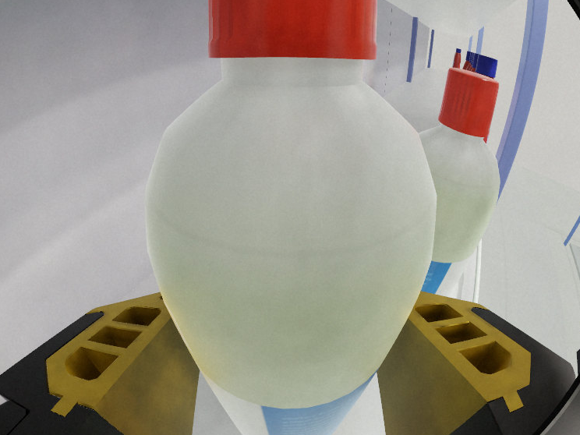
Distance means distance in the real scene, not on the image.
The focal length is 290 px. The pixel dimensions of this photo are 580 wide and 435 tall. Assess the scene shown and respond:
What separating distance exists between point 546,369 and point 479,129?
103 mm

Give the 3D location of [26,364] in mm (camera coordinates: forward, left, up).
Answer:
(34, 53, -30)

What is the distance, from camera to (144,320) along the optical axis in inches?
2.83

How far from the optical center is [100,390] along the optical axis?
0.114 feet

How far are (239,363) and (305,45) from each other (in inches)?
1.81

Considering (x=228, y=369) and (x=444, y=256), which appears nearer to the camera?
(x=228, y=369)

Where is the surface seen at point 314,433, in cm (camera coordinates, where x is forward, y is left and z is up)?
(7.5, -0.8, -7.1)

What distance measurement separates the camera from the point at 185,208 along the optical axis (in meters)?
0.033

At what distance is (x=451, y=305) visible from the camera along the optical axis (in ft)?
0.225

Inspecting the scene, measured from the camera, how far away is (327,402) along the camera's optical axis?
0.176 feet

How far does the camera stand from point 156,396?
0.052 m

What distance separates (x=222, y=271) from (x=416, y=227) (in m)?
0.025

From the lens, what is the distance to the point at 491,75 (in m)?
0.275

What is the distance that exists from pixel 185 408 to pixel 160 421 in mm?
18

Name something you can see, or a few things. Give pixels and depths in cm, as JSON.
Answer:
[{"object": "white guard rail", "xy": [479, 251], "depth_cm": 25.0}, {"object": "red capped bottle", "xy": [306, 170], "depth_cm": 3.0}]

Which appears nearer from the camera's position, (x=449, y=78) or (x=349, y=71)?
(x=349, y=71)

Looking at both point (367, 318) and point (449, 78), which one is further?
point (449, 78)

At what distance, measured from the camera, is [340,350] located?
0.038 meters
